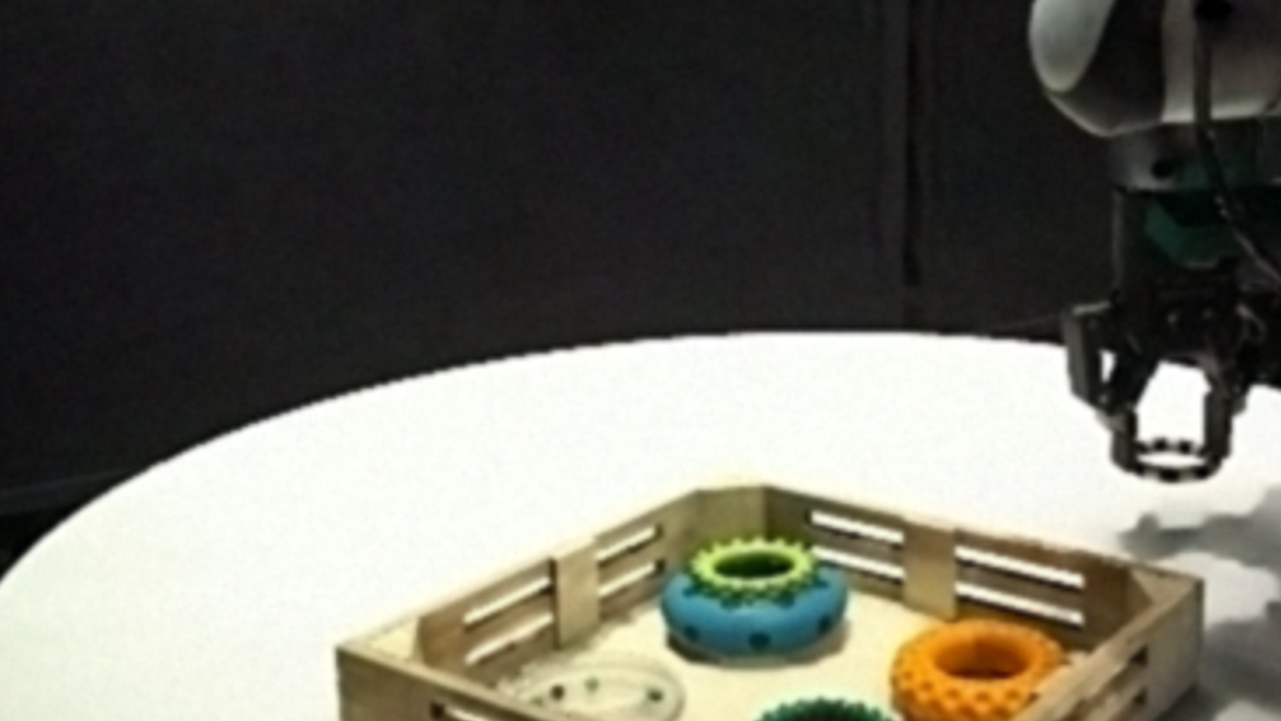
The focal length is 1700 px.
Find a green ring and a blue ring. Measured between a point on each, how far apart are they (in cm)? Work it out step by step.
Green ring: pixel (803, 554), depth ~ 90.3 cm
Blue ring: pixel (827, 596), depth ~ 87.8 cm
Difference across the image ~ 2.2 cm
Depth difference = 90.3 - 87.8 = 2.5 cm
Straight-line distance = sqrt(difference across the image**2 + depth difference**2) = sqrt(2.2**2 + 2.5**2) = 3.3 cm
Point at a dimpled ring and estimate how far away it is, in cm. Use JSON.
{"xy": [1016, 652], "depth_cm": 83.4}
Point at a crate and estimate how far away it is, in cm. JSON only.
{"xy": [432, 698], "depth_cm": 73.6}
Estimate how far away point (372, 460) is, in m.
1.18
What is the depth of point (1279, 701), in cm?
82.0
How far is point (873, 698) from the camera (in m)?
0.82
